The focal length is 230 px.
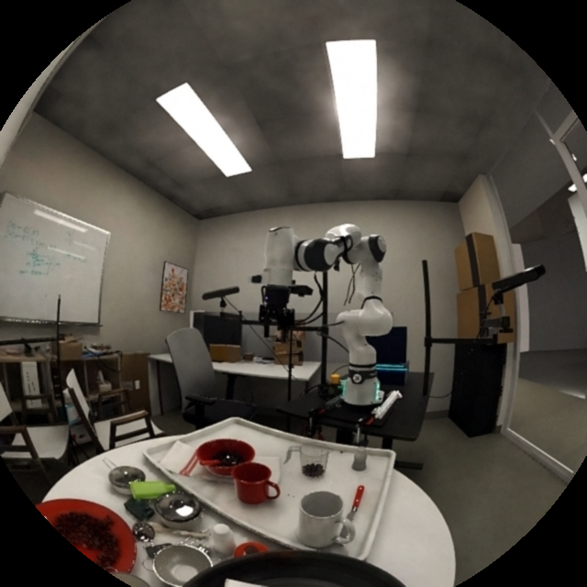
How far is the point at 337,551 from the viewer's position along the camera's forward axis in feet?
0.72

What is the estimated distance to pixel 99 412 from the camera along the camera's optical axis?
1.05 m

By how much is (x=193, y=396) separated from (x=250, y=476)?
44.67 inches

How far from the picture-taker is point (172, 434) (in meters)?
1.76

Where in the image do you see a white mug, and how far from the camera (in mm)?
(314, 510), 315 mm

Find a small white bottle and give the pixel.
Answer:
(229, 547)

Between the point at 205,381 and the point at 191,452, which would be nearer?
the point at 191,452

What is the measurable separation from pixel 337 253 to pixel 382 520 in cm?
72.9

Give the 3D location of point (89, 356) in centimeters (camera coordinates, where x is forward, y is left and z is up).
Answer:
(123.8, 156.9, -48.3)

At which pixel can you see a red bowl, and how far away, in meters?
(217,445), 0.568 meters

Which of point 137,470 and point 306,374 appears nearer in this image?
point 137,470

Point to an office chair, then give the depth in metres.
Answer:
[191, 374], 1.654 metres

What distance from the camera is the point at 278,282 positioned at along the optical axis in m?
0.65

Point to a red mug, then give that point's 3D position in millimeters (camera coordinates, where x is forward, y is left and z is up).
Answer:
[253,490], at (366, 86, -424)

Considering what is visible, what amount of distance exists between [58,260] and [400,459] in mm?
3282

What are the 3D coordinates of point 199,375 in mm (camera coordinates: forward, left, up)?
(1747, 790, -690)

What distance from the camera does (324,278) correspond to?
1.21 m

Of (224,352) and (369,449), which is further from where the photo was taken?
(224,352)

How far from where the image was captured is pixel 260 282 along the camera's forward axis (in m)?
0.66

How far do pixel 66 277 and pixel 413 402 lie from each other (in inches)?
101.46

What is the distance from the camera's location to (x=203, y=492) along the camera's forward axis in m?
0.38

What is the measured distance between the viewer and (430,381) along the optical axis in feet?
3.89
